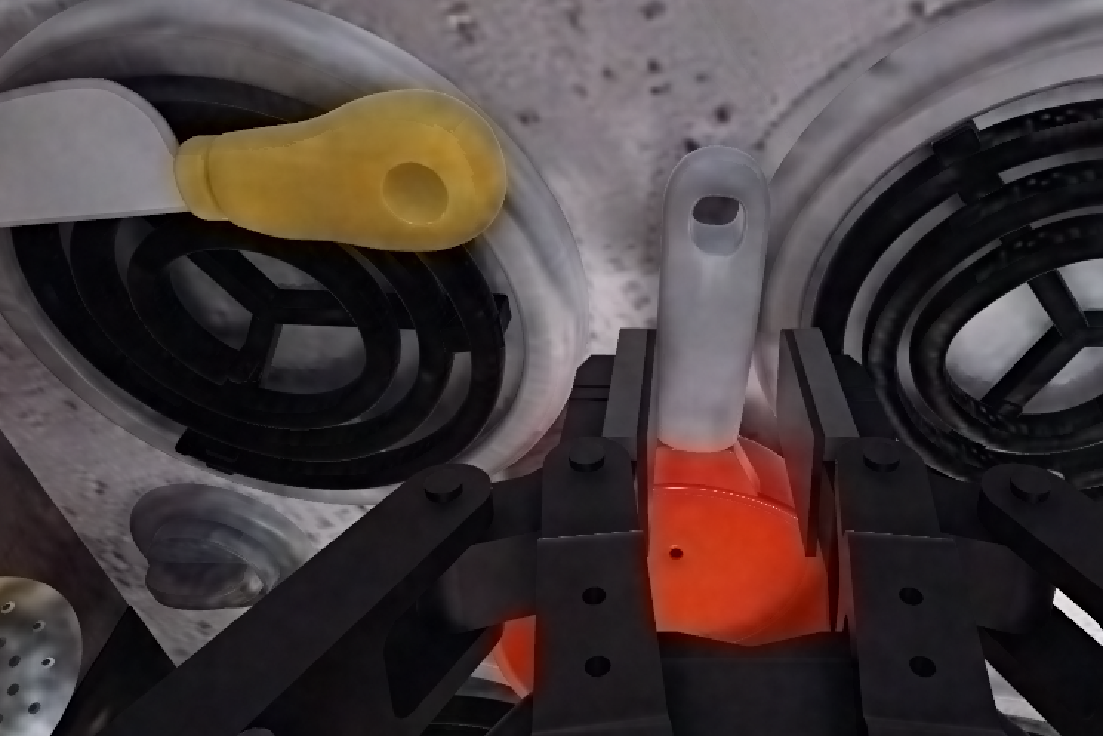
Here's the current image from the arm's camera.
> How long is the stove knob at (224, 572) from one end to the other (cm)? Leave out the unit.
3.5
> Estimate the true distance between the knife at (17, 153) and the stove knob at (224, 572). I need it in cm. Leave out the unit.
14.3
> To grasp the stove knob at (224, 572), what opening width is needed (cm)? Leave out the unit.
2.5
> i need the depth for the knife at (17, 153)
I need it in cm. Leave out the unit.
15.8
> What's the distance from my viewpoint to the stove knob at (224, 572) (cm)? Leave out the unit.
25.1
